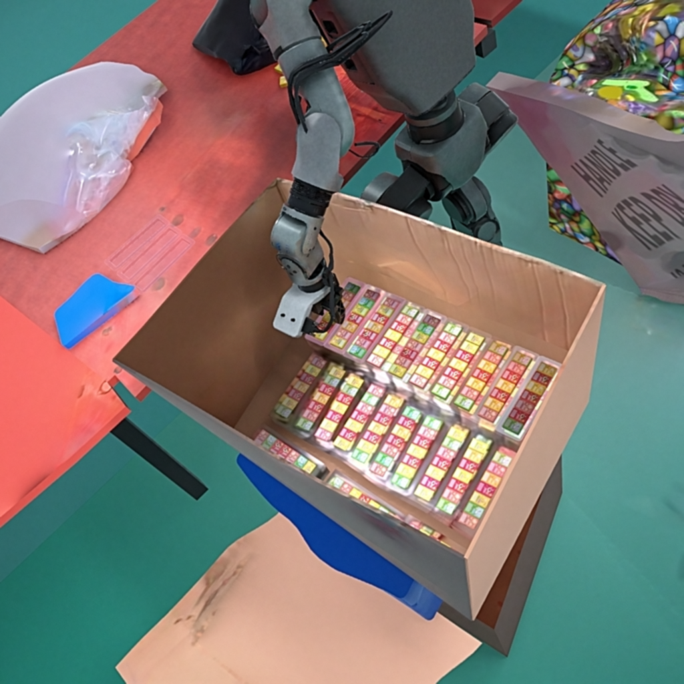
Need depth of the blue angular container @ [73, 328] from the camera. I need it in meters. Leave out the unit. 1.2
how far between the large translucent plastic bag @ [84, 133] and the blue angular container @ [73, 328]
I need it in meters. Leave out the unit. 0.4
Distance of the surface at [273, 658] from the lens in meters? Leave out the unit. 1.2
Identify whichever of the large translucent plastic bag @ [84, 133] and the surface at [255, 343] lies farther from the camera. large translucent plastic bag @ [84, 133]
